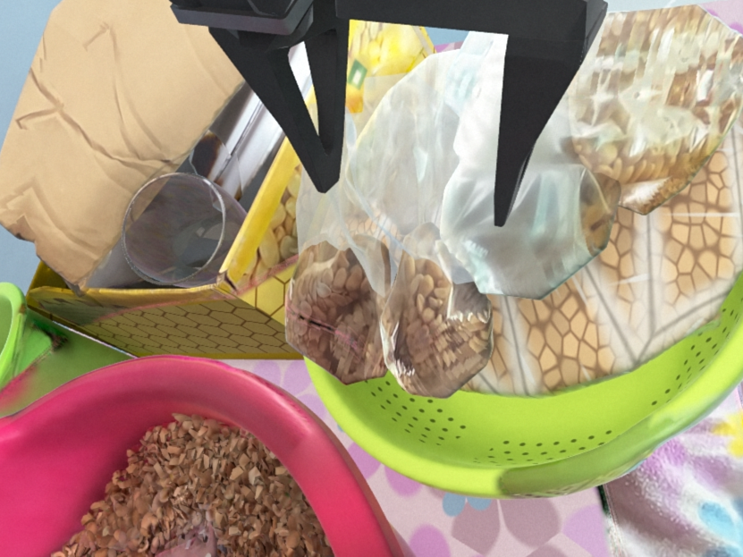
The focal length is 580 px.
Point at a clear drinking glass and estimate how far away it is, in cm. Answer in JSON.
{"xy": [174, 212], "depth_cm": 46.7}
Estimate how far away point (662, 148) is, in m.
0.300
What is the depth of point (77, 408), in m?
0.367
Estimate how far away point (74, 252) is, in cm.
42.6
